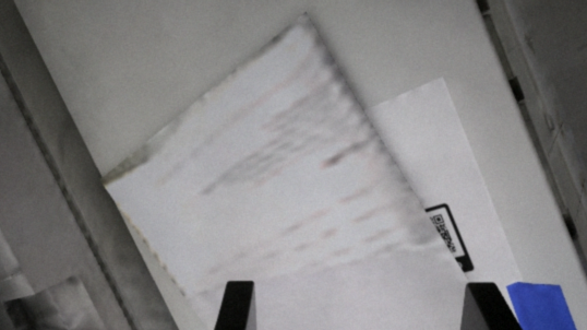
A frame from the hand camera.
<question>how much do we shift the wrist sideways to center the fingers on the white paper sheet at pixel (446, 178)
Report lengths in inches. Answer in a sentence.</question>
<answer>Lining my fingers up with the white paper sheet at pixel (446, 178) takes a sideways move of 2.0 inches to the right.</answer>
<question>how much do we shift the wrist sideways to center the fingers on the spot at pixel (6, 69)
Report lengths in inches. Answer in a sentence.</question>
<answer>Lining my fingers up with the spot at pixel (6, 69) takes a sideways move of 8.7 inches to the left.</answer>
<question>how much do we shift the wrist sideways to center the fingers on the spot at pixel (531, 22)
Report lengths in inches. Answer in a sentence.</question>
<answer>Lining my fingers up with the spot at pixel (531, 22) takes a sideways move of 4.4 inches to the right.</answer>
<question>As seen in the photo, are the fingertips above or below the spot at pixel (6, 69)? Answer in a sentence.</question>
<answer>In the photo, the fingertips are below the spot at pixel (6, 69).</answer>
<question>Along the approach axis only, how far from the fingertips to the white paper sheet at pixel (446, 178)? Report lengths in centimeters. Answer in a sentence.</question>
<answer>The axial distance from the jaws to the white paper sheet at pixel (446, 178) is 11.5 centimeters.</answer>
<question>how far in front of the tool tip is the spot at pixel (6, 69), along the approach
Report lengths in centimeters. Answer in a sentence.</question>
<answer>Looking down the gripper's axis, the fingertips are behind the spot at pixel (6, 69) by 24.4 centimeters.</answer>
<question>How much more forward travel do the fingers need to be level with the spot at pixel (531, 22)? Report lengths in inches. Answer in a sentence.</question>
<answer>Only counting the approach direction, the spot at pixel (531, 22) is forward of the fingertip plane by 7.7 inches.</answer>
